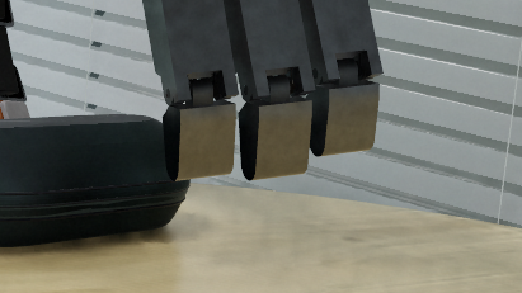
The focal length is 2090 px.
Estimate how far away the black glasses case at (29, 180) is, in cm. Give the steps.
True size: about 6.5 cm
Edge pixels: (26, 118), (33, 245)
Size in pixels = sqrt((33 - 26)^2 + (245 - 118)^2) = 127 px
Depth = focal length * true size / size in pixels = 2090 * 6.5 / 127 = 107.0 cm
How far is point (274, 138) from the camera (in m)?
0.995
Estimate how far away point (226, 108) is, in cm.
98.2
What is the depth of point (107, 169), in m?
1.026
